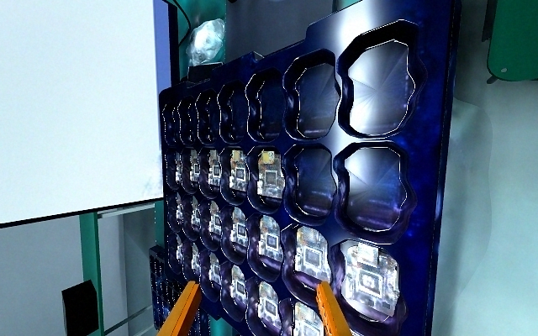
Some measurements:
> remaining gripper advance to the point at (305, 143), in mm?
79
> remaining gripper advance to the dark tray @ (253, 105), in mm?
134
> remaining gripper advance to the point at (329, 191), in mm?
73
> remaining gripper advance to the point at (359, 157), in mm?
63
> lateral offset of the dark tray @ (253, 105) from the gripper fingers, in mm? Positive means right.
-12
> Is the gripper pointing at the point at (329, 191) tightly enough, meaning within 30 mm? Yes or no?
no
